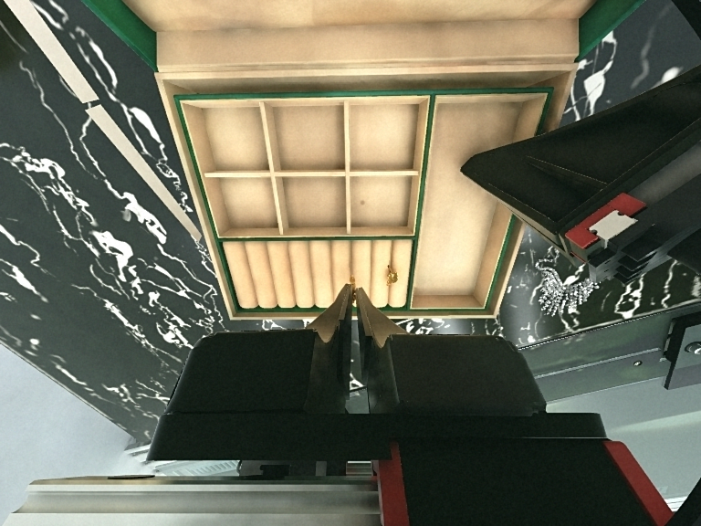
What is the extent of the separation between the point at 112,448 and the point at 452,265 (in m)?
0.620

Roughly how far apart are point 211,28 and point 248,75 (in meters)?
0.029

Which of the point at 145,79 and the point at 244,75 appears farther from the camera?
the point at 145,79

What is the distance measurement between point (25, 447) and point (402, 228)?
578 mm

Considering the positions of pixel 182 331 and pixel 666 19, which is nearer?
pixel 666 19

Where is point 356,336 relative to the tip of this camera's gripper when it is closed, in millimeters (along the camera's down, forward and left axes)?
(77, 138, -6)

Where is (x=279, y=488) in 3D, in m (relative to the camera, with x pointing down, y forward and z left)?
(0.029, 0.030, 0.009)

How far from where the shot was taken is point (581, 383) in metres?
0.312

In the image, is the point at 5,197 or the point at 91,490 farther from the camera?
the point at 5,197

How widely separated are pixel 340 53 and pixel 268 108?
52 mm

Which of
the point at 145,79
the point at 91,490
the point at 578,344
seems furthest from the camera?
the point at 578,344

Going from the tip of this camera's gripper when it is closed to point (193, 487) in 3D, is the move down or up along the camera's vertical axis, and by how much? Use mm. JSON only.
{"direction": "down", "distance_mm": 16}

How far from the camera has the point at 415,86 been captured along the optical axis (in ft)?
0.476

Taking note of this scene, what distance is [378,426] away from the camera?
0.096 ft

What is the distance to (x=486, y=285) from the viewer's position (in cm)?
18.9

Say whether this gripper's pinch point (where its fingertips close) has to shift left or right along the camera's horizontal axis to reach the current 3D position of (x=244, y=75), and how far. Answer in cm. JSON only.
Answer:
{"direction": "left", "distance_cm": 5.8}

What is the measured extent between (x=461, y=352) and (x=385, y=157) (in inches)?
6.08

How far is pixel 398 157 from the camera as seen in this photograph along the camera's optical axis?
0.527 ft

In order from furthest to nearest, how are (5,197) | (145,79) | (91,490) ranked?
(5,197) > (145,79) > (91,490)

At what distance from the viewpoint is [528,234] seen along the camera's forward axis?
0.225 meters

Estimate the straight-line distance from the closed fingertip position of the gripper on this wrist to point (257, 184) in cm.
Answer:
10.2

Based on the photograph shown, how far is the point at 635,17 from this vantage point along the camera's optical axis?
0.157m

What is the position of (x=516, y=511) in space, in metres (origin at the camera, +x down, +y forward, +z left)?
(0.027, 0.025, -0.018)

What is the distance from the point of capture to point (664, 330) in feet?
0.903

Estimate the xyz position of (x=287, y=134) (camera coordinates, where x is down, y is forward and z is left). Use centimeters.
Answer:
(-8.6, 15.5, 4.3)

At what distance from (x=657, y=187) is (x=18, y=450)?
65.9cm

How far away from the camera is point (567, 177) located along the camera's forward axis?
0.353ft
